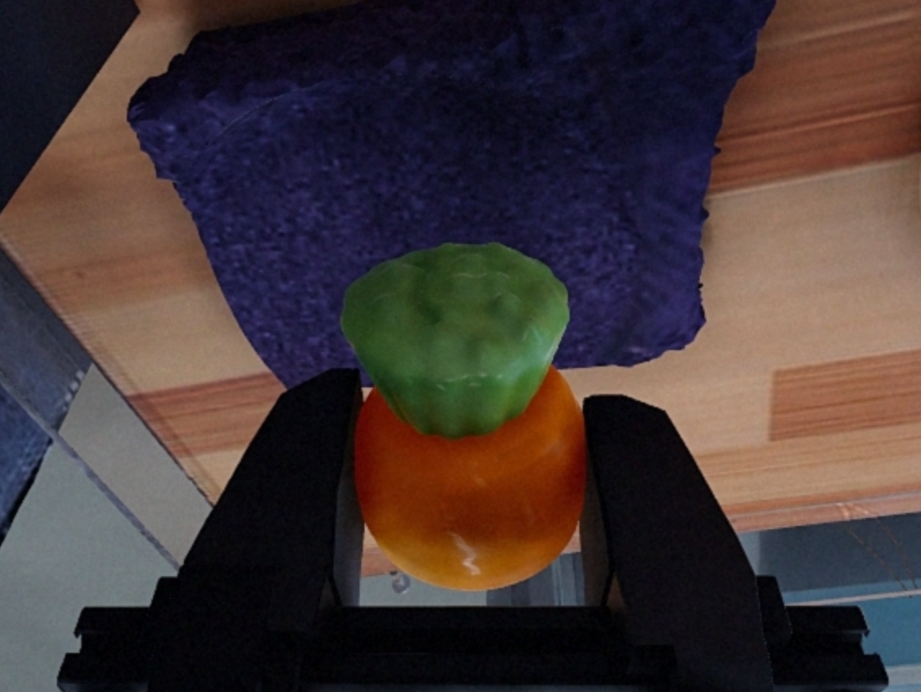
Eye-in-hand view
Prompt: Tell me how long the orange vegetable near (477, 440) is, end to end.
Response: Approximately 5.1 centimeters

Prompt: Width of the orange vegetable near (477, 440) greater than 2 centimeters? (Y/N)
Response: Y

Prompt: Camera-to-orange vegetable near (477, 440) range?
Response: Approximately 10.6 centimeters

